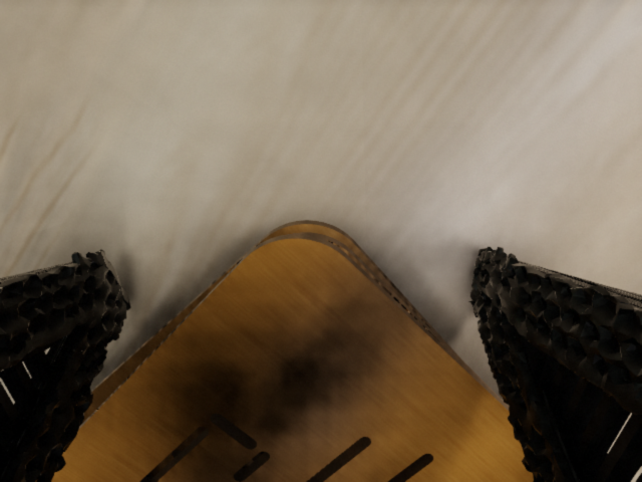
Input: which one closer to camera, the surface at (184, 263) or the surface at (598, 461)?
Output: The surface at (598, 461).
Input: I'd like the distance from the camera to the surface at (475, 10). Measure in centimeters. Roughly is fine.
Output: About 8 centimetres.
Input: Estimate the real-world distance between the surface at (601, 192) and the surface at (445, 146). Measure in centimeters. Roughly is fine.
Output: About 4 centimetres.
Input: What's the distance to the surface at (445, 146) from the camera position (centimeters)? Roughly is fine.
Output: About 9 centimetres.
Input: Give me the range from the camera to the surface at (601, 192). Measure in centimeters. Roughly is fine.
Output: About 9 centimetres.
